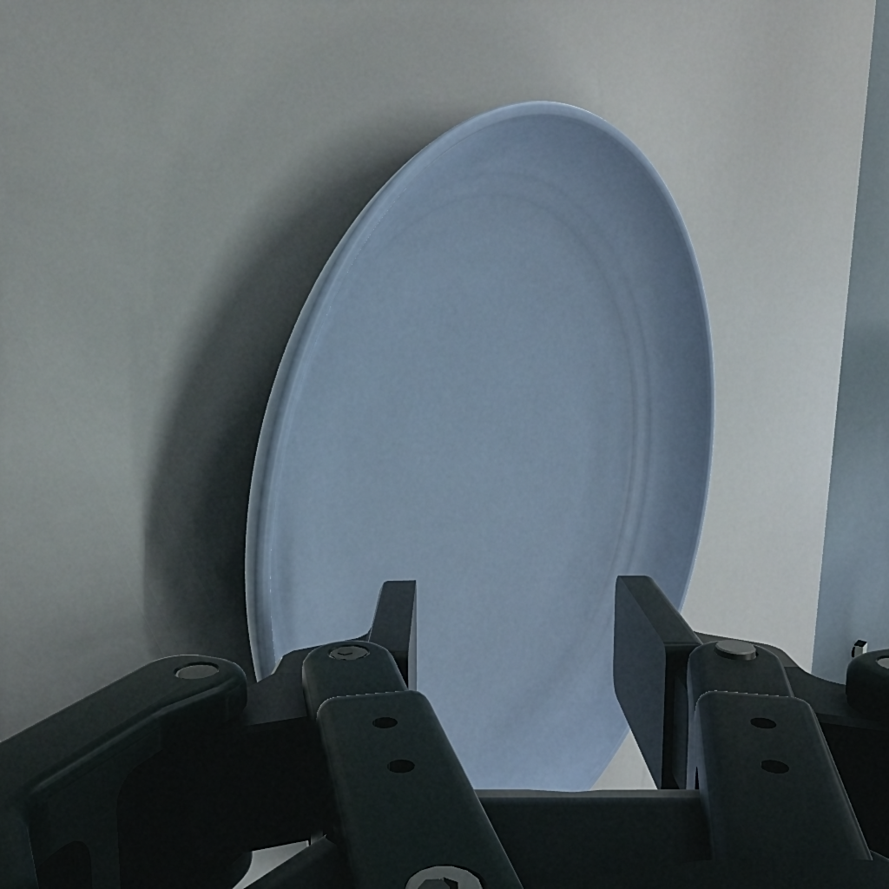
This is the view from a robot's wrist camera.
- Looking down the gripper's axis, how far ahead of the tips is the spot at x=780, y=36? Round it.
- Approx. 25cm.
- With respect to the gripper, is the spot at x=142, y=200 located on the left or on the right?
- Left.
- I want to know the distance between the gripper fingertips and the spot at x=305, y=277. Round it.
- Approx. 9cm.
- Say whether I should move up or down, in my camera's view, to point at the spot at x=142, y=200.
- Up.
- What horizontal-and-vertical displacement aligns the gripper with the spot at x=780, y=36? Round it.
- 13cm to the right, then 17cm up.
